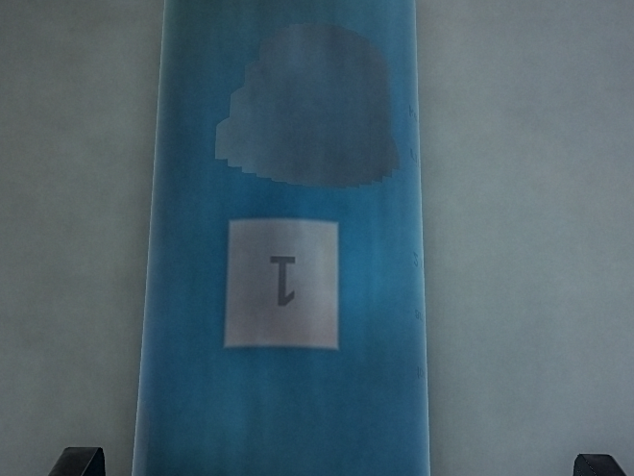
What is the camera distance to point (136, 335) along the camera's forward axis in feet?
0.733

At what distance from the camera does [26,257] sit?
23.1 cm

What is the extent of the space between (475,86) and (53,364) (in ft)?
0.456

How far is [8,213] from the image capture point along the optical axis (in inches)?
9.24

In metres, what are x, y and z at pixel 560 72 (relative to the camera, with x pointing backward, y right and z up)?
(-0.248, 0.070, 0.048)

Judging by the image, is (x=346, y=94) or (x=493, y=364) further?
(x=493, y=364)

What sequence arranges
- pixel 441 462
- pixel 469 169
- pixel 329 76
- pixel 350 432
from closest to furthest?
1. pixel 350 432
2. pixel 329 76
3. pixel 441 462
4. pixel 469 169

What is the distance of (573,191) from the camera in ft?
0.774

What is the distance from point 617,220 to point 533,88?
4.5 cm

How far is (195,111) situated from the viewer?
0.182 metres

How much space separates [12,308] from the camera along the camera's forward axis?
0.742ft

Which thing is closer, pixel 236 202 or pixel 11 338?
pixel 236 202

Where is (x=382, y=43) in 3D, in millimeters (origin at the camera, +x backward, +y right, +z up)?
(-190, 15, 43)

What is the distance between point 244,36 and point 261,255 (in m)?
0.049

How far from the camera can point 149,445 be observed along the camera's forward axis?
16.7 cm

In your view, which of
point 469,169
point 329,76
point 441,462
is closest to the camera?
point 329,76

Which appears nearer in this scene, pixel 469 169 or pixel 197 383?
pixel 197 383

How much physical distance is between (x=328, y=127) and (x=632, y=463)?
0.115 meters

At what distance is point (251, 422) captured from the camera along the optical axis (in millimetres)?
156

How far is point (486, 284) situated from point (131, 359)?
95 mm

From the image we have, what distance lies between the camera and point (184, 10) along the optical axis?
194mm

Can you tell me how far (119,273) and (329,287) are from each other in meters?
0.084

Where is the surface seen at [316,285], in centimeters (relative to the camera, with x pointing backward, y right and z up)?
(-16.5, 0.0, -0.9)
